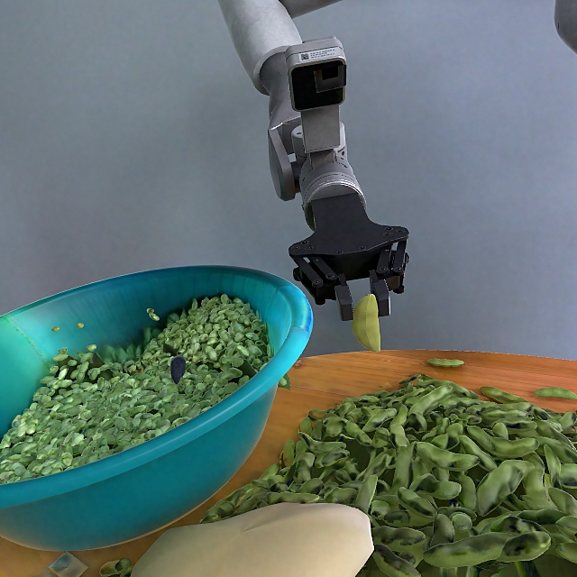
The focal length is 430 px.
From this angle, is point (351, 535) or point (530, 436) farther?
point (530, 436)

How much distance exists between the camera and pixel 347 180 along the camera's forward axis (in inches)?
15.28

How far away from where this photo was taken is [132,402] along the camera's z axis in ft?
1.52

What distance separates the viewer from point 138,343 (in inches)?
24.73

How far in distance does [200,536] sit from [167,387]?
0.21 meters

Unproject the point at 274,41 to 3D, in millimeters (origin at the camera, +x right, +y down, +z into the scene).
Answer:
(-17, -307, 541)

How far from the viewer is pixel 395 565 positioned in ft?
0.81

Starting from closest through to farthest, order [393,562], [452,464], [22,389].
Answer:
1. [393,562]
2. [452,464]
3. [22,389]

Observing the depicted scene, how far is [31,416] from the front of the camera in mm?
506

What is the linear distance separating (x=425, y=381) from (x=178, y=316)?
35.4 cm

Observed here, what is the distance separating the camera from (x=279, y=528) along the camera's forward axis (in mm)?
266

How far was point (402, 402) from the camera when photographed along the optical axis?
17.01 inches

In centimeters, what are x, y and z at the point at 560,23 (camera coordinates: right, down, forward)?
(26.2, -25.5, 41.8)

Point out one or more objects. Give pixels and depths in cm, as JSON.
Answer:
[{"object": "green edamame pod", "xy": [364, 328], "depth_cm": 28.5}, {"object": "teal basin", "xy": [75, 349], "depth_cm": 59.5}]

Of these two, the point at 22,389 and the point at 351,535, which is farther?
the point at 22,389

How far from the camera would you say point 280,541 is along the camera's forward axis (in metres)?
0.26

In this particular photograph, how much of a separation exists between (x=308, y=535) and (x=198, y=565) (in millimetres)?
69

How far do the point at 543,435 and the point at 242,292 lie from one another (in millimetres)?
365
